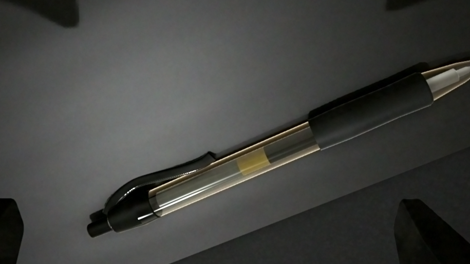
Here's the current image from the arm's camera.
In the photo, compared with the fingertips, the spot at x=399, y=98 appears higher.
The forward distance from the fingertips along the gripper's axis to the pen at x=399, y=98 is 4.9 cm.
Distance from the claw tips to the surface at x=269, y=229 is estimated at 10.3 cm.
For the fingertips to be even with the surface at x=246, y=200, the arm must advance 5.2 cm.
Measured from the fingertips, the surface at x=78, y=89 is 6.6 cm away.
